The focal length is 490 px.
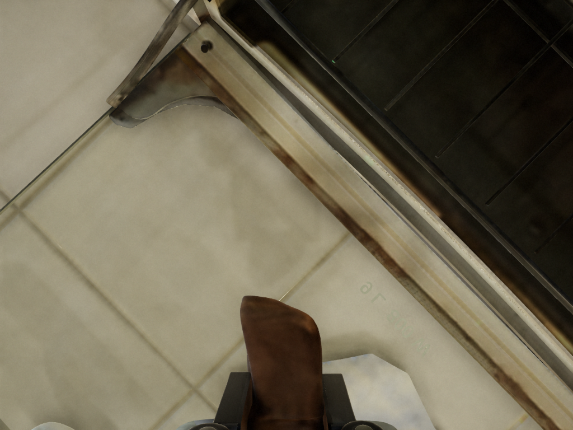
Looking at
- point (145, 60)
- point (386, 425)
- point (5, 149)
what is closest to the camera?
point (386, 425)

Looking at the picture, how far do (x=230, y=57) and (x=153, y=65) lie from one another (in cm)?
5.1

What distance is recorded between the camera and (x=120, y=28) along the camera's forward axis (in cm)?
21.8

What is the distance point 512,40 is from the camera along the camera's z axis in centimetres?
18.3

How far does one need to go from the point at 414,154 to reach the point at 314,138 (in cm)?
5.1

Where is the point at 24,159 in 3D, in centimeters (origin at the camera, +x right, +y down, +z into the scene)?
(-11.6, -2.5, 21.7)

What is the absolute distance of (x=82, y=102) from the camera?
0.714 feet

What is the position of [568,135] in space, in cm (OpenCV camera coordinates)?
(10.5, -3.0, 18.2)

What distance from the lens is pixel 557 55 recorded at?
0.599ft

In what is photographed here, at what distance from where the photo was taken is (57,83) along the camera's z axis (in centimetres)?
21.8

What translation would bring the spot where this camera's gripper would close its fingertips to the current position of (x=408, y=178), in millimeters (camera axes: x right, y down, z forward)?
(45, -75, 18)

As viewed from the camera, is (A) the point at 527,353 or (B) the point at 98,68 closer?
(A) the point at 527,353

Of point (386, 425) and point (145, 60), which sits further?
point (145, 60)

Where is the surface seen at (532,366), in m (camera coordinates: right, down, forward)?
(0.093, 0.057, 0.183)

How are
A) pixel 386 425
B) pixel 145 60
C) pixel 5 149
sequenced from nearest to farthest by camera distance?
1. pixel 386 425
2. pixel 145 60
3. pixel 5 149

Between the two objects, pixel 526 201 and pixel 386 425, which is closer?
pixel 386 425

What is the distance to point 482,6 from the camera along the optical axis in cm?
18.3

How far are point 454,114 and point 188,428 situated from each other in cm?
13.9

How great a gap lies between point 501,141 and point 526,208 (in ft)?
0.09

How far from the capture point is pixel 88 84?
0.715 ft

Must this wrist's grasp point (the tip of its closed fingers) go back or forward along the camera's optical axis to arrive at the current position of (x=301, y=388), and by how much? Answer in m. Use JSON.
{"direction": "back", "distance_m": 0.024}

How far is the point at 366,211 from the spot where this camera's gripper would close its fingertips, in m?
0.07

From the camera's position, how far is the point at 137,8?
0.22 m

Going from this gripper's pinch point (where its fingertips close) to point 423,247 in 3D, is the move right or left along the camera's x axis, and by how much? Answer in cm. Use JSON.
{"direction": "right", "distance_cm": 5.2}

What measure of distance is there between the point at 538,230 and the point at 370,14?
102mm

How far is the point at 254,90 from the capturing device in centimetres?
18.5
